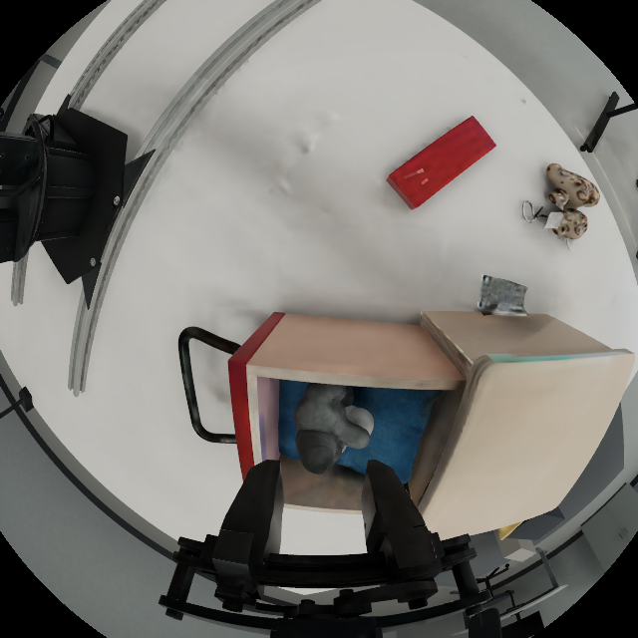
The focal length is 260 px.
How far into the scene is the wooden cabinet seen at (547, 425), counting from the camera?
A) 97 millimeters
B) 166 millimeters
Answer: A) 97 millimeters
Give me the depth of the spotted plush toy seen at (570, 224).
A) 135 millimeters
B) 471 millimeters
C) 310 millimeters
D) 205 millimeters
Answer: A) 135 millimeters
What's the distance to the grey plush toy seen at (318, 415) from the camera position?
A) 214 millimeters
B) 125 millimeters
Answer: B) 125 millimeters
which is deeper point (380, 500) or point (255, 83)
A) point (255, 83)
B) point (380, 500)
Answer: A) point (255, 83)
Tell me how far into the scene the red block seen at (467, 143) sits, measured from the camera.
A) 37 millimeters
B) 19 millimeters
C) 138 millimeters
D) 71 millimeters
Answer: C) 138 millimeters
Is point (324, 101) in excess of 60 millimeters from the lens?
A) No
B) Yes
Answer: B) Yes
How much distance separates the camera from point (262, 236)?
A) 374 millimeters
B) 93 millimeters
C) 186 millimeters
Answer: C) 186 millimeters
